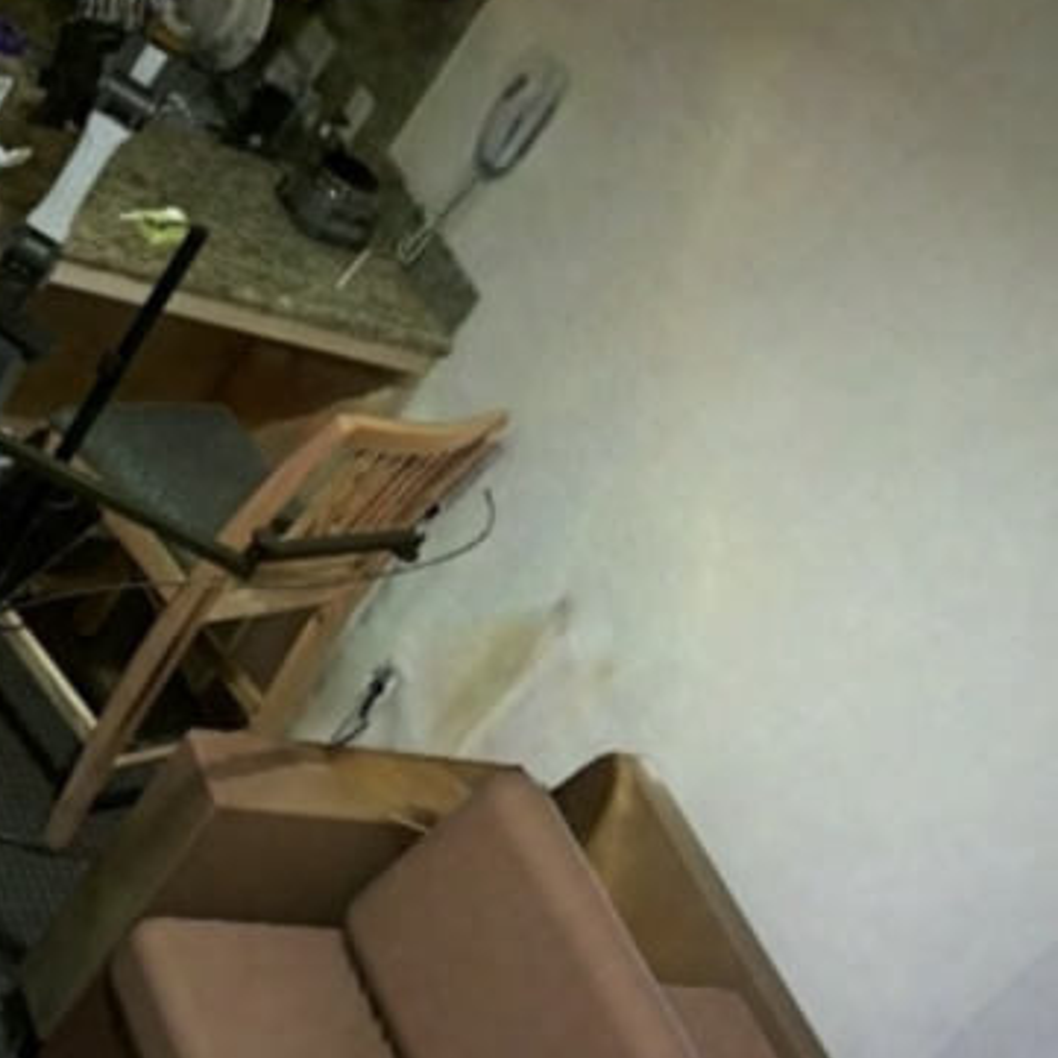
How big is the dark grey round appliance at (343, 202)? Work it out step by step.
True size ≈ 20.2 cm
Endpoints: (284, 172), (380, 221)
Apparent size = √((380 - 284)² + (221 - 172)²) = 108 px
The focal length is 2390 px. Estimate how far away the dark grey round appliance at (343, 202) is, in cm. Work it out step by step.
Depth = focal length · true size / apparent size = 2390 · 20.2 / 108 = 447.0 cm
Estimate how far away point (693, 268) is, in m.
3.964
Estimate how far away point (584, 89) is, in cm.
424.0
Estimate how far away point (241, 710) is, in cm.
476.3
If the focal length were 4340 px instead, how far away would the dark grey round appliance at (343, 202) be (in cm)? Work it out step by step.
Depth = focal length · true size / apparent size = 4340 · 20.2 / 108 = 811.7 cm
